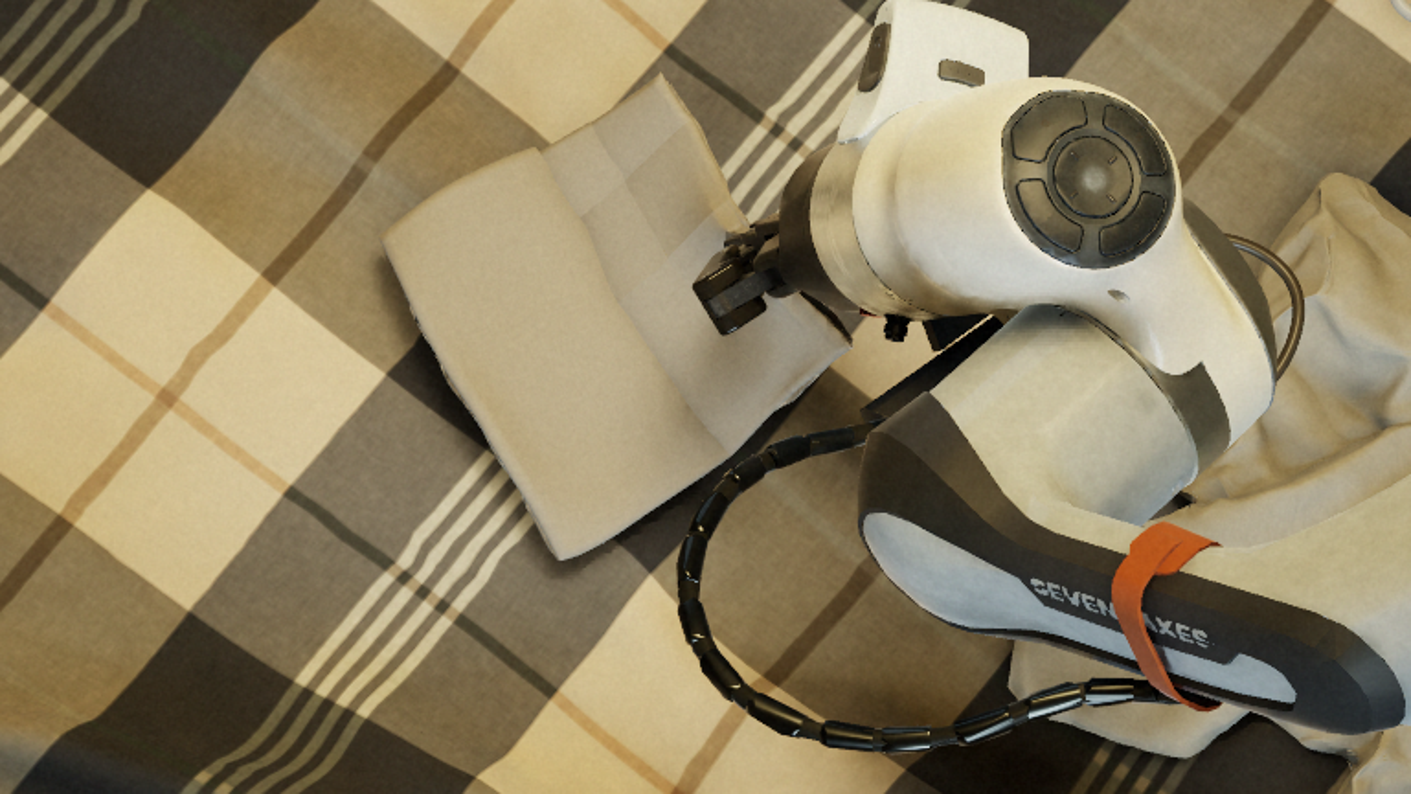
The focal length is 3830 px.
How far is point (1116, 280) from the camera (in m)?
1.44
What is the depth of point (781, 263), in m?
1.64
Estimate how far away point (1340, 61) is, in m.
1.94
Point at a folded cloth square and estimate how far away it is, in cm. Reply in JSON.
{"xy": [581, 282], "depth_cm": 182.3}
